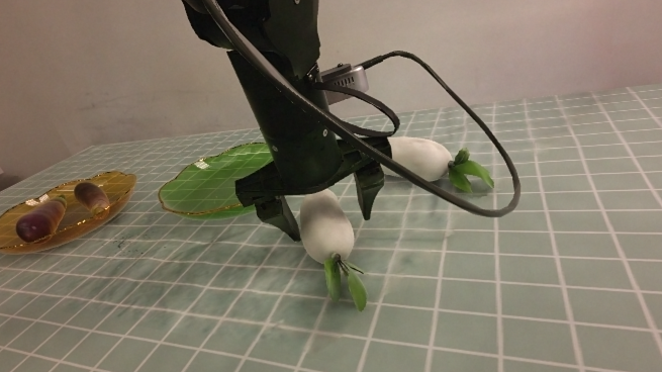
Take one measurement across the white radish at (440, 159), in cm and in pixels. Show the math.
True span: about 4.1 cm
Opposite edges: (435, 179), (444, 147)
Apparent span = sqrt((444 - 435)^2 + (179 - 147)^2) = 33 px
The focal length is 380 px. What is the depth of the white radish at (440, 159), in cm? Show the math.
Depth = focal length * true span / apparent span = 380 * 4.1 / 33 = 47.2 cm
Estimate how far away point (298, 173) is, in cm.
31.8
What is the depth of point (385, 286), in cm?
35.7
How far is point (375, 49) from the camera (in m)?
0.740
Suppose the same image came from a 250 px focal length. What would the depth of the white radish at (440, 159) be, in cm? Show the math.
Depth = focal length * true span / apparent span = 250 * 4.1 / 33 = 31.1 cm
